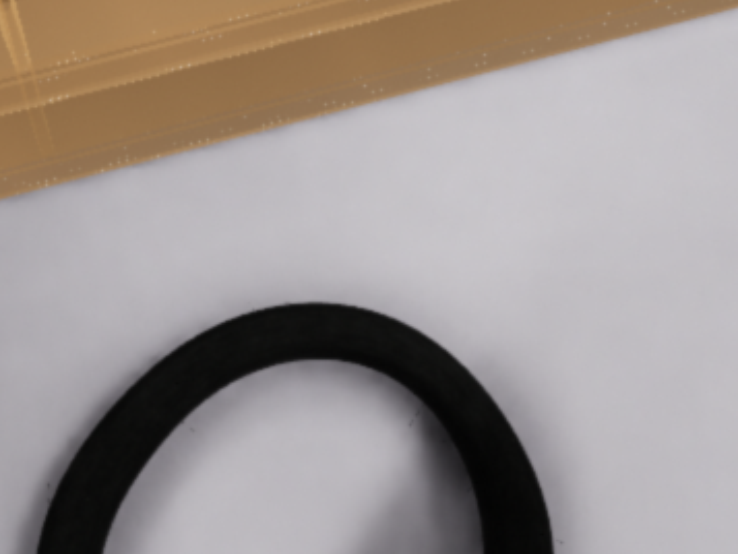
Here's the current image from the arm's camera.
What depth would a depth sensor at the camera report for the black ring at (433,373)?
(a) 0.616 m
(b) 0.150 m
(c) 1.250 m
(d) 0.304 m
(b)
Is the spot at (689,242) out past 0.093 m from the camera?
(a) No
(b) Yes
(b)
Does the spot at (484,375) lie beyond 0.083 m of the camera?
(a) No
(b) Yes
(b)
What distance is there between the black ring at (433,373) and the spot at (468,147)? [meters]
0.025 m.
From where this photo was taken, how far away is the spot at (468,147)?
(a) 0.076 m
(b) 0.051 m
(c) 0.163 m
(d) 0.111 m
(c)
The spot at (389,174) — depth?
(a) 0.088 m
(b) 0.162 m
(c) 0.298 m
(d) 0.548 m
(b)
